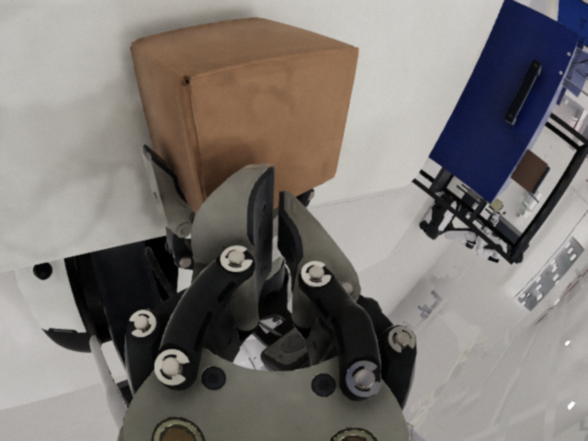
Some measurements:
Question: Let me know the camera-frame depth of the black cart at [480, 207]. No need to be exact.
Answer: about 162 centimetres

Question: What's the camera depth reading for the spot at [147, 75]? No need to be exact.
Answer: about 11 centimetres

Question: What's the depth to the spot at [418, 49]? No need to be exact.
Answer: about 28 centimetres

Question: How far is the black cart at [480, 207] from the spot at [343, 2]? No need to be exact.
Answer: about 184 centimetres

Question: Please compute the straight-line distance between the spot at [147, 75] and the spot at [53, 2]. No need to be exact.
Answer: about 7 centimetres

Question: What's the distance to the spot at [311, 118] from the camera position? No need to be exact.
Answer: about 12 centimetres

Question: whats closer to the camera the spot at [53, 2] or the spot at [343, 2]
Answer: the spot at [53, 2]

